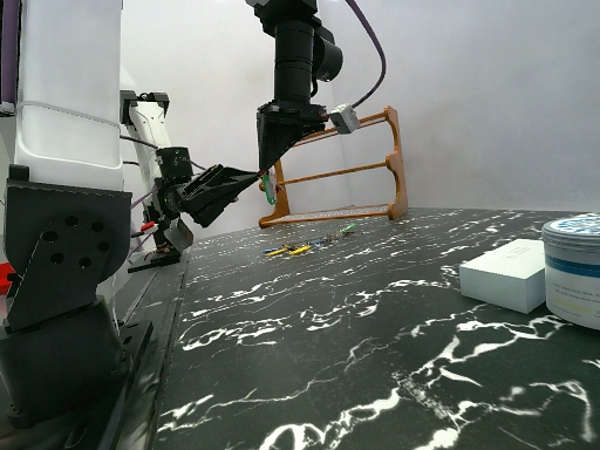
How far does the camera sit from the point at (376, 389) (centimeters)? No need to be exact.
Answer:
17
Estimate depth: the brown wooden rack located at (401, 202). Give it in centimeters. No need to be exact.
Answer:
79
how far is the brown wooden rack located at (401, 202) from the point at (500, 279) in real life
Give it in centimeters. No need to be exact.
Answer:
58
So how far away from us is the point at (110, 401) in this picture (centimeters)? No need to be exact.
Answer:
17
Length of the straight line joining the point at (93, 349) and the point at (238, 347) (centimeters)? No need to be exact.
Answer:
11
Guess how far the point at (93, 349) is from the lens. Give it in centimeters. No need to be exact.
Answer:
18
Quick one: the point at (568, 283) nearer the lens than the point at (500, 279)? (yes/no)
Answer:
yes
